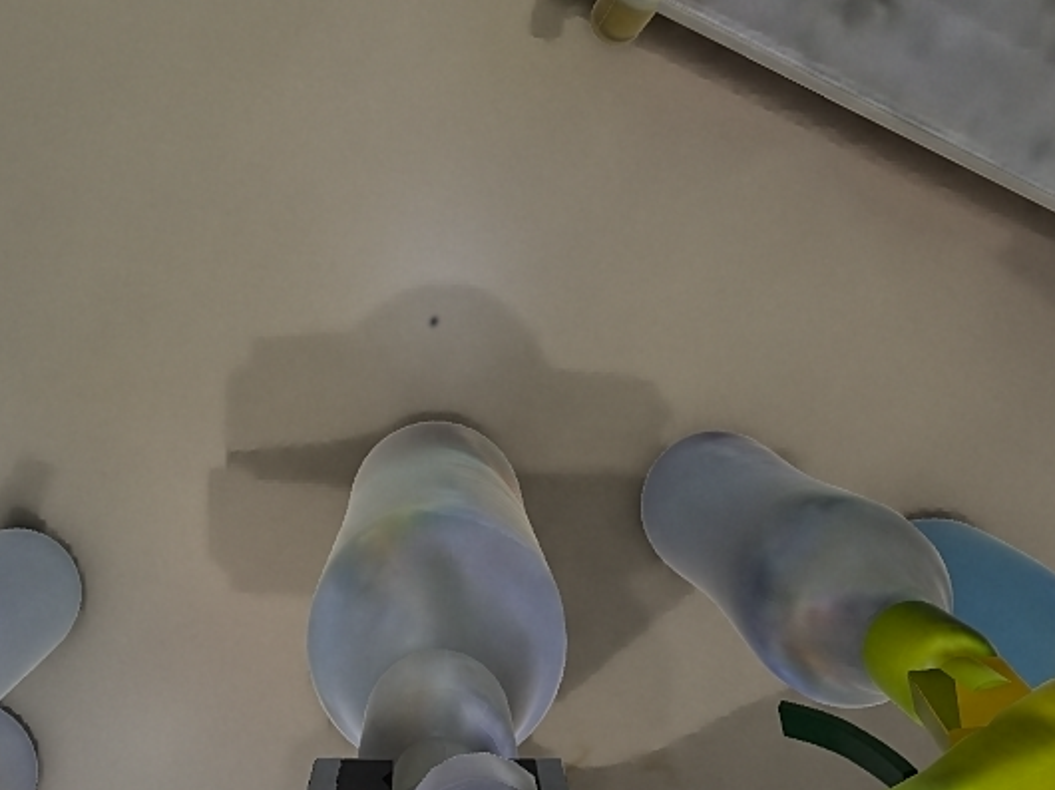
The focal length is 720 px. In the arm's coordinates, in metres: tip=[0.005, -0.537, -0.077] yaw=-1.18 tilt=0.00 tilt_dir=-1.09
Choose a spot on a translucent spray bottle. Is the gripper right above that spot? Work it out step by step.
Translucent spray bottle: at (705, 490)
Where the gripper would land: (438, 734)
Error right in the image ~ 0.117 m
Error up in the image ~ 0.008 m
Image right, in the arm's axes = (cos(yaw), sin(yaw)) = (cos(-1.18), sin(-1.18)) = (0.381, -0.925)
Image up, in the arm's axes = (-sin(yaw), cos(yaw)) = (0.925, 0.381)
Move = error right * image right + error up * image up = 0.117 * (0.381, -0.925) + 0.008 * (0.925, 0.381) = (0.052, -0.105) m
New position = tip + move = (0.005, -0.537) + (0.052, -0.105) = (0.057, -0.642) m
Distance to move = sqrt(0.052**2 + (-0.105)**2) = 0.117 m
Lined up (within 0.02 m)? 0.117 >= 0.02, so no
